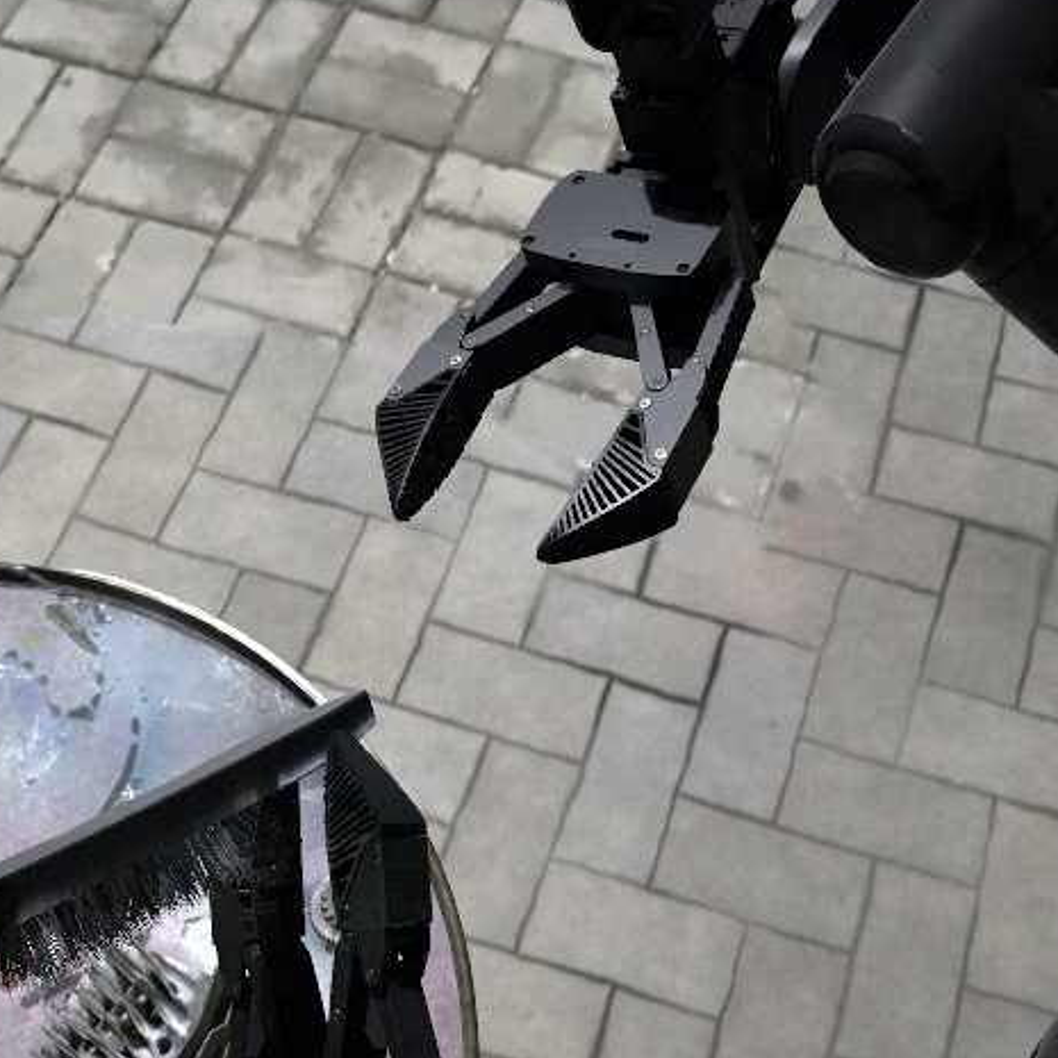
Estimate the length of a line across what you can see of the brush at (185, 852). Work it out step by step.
Physical size ≈ 4.4 cm
Endpoints: (153, 787), (208, 898)
Size in the image = sqrt((208 - 153)^2 + (898 - 787)^2) = 124 px
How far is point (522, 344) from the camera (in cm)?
69.5
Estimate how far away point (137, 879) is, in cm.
57.5
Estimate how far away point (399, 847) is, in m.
0.640
